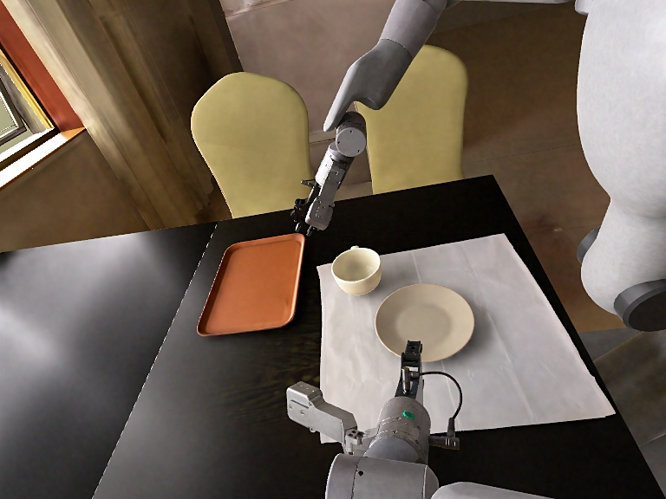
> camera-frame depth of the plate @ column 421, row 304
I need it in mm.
737 mm.
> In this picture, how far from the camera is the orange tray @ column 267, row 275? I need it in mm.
917 mm.
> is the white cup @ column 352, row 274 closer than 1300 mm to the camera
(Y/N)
Y.
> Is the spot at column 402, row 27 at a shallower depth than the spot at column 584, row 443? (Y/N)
N.
